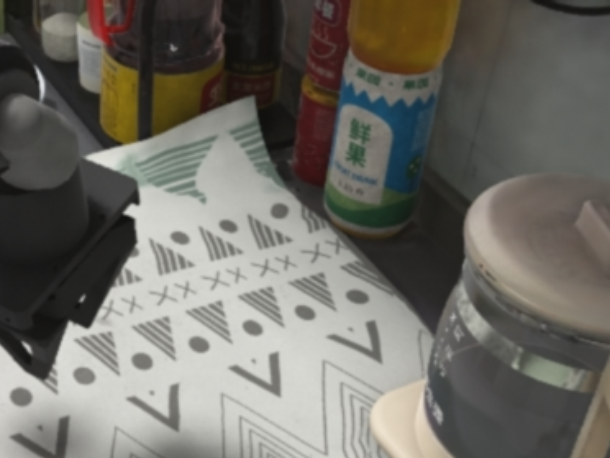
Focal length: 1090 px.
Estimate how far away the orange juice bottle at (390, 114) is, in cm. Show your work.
True span ≈ 7.4 cm
Edges: (338, 104), (432, 123)
Span in the image = √((432 - 338)² + (123 - 104)²) = 96 px
Depth = focal length × true span / span in the image = 1090 × 7.4 / 96 = 84.0 cm
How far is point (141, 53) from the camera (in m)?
0.849
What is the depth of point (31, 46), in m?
1.068
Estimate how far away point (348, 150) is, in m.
0.855
